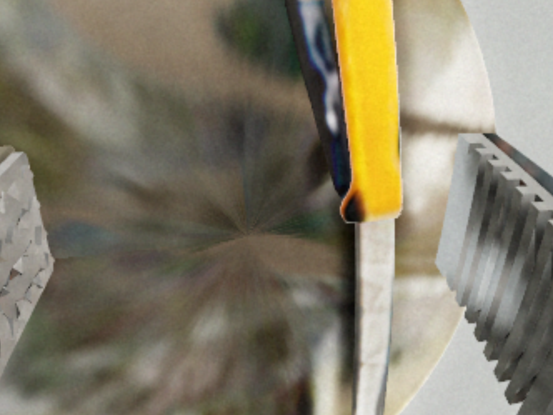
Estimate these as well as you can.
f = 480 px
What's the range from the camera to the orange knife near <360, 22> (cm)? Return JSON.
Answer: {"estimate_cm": 12.0}
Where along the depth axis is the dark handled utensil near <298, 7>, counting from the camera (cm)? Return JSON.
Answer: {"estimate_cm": 11.8}
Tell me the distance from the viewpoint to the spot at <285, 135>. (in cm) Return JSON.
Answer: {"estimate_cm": 12.4}
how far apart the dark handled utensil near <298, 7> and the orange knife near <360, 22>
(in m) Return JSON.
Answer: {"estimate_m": 0.017}
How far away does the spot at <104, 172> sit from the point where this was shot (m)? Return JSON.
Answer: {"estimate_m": 0.102}
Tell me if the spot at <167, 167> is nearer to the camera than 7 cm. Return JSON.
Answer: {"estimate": false}
